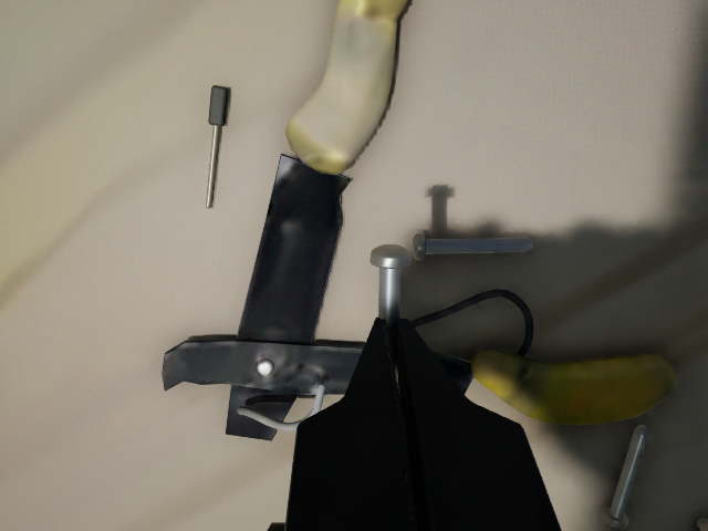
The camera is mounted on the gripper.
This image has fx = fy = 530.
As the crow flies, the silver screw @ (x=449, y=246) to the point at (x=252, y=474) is 9 centimeters.
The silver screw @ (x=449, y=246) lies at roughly 14 centimeters from the camera.
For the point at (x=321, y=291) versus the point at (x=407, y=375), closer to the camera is the point at (x=407, y=375).
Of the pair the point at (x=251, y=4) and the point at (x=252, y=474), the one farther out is the point at (x=252, y=474).
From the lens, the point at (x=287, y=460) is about 16 centimeters away.
